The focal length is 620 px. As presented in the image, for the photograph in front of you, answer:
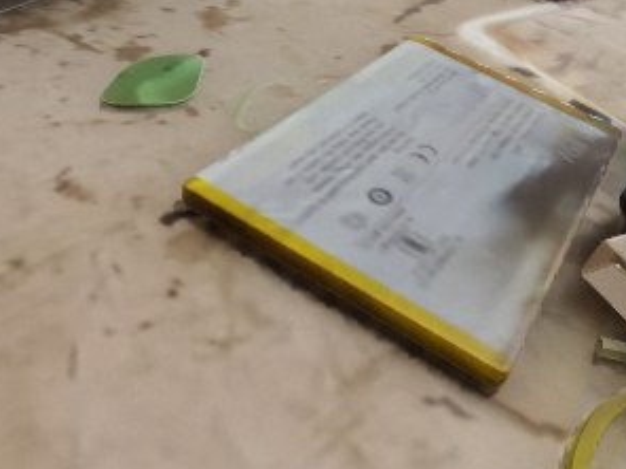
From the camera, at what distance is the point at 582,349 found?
0.338ft

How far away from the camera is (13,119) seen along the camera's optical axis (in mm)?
127

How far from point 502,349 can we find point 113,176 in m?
0.075

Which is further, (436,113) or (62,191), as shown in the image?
(436,113)

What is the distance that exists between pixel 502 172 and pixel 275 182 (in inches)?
1.90

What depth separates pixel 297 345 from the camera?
9.7 cm

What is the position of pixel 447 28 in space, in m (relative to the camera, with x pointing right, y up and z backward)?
(0.043, 0.065, -0.188)

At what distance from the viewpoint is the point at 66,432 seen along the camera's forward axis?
0.084 meters

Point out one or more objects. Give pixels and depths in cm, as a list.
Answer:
- phone battery (377, 205): 11.4 cm

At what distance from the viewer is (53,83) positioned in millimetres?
137

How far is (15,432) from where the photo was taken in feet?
0.275

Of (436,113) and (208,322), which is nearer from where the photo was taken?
(208,322)

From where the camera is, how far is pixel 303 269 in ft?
0.343

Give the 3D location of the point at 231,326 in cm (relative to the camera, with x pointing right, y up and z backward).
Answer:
(-1.2, -1.4, -9.8)

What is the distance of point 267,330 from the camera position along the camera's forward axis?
9.9cm

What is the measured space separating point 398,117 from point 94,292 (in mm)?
72

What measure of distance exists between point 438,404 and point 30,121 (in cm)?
9.3

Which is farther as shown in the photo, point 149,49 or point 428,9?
point 428,9
